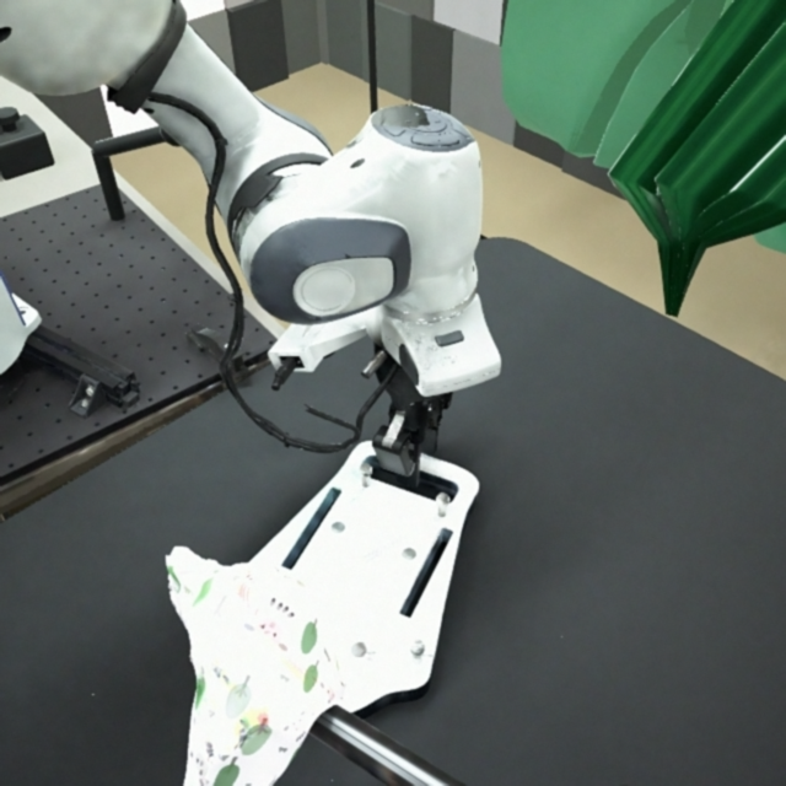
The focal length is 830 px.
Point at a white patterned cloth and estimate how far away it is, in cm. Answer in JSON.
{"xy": [264, 722], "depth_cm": 39.9}
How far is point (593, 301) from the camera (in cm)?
100.5
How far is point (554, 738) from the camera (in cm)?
62.7
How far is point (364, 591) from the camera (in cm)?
69.7
